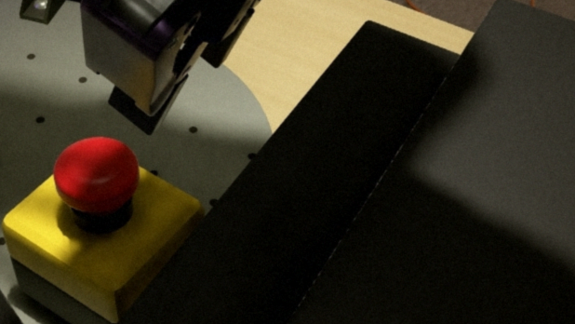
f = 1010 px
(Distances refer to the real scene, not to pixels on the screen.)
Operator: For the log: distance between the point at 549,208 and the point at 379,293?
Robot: approx 3.2 in
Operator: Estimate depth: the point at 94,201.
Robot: The depth is 17.2 in.
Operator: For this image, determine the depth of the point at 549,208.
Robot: The camera is 15.4 in from the point at 549,208.
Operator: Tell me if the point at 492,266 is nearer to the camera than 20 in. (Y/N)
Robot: Y
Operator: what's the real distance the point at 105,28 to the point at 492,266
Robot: roughly 6.8 in
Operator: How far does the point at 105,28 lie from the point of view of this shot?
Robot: About 11.0 in.
